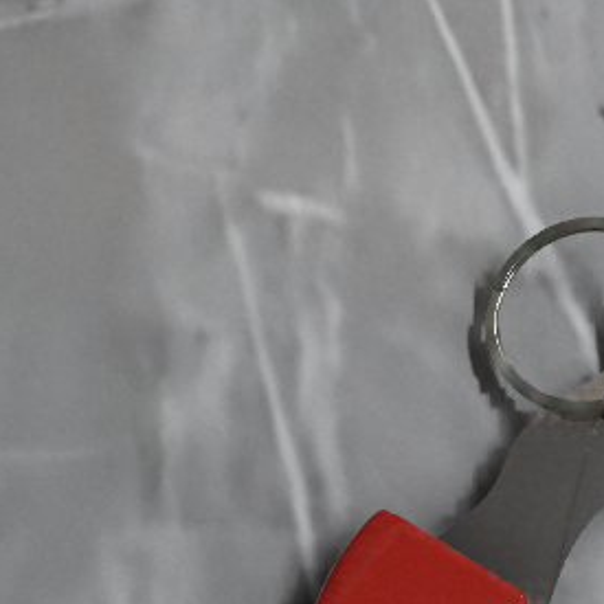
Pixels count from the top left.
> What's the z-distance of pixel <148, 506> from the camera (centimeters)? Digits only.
14.7
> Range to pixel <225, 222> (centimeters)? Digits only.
16.1
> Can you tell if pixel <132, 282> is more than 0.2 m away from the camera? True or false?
false
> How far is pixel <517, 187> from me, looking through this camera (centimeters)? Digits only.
16.2
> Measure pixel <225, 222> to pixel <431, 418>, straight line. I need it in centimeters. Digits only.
3.6
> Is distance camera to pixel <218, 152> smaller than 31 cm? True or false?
true
